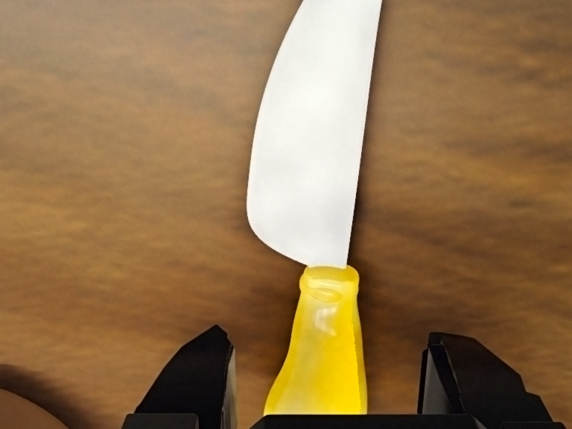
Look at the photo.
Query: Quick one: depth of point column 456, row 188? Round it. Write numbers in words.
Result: six inches
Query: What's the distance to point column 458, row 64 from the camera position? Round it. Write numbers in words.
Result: five inches
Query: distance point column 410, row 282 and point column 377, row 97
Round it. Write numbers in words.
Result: two inches
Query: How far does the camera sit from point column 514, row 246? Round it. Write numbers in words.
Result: six inches
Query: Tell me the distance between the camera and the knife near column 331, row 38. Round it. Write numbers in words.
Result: five inches
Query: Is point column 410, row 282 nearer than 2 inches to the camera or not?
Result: no
